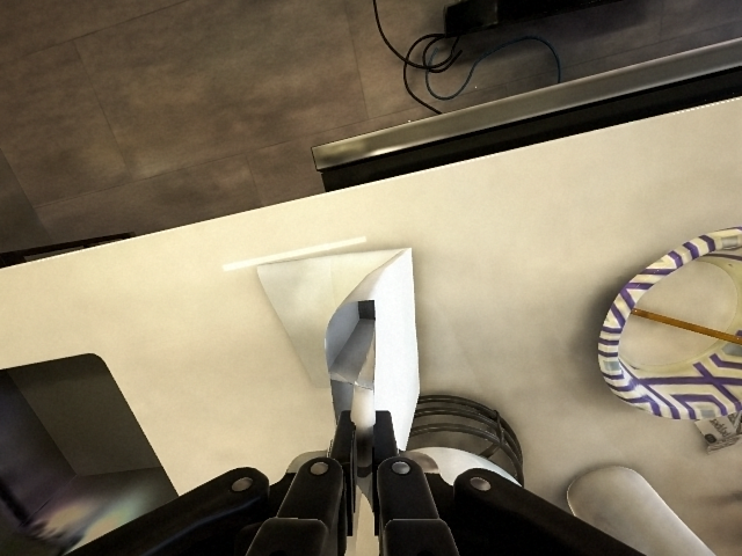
For the TCP to reach the thin amber-brown stick, what translation is needed in the TCP frame? Report lengths in millimeters. Use a full sentence. Answer: To bring the fingertips to the thin amber-brown stick, the gripper must move 241 millimetres to the right, 34 millimetres up and 96 millimetres forward.
Would you say the black wire towel holder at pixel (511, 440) is less than 100 millimetres from the gripper's fingertips? (yes/no) Answer: No
how far left-right is the pepper packet at pixel (718, 428) relative to the hand
Report lengths in millimeters. Use a full sentence. Answer: Seen from the wrist camera, the pepper packet at pixel (718, 428) is offset from the fingertips by 320 millimetres to the right.
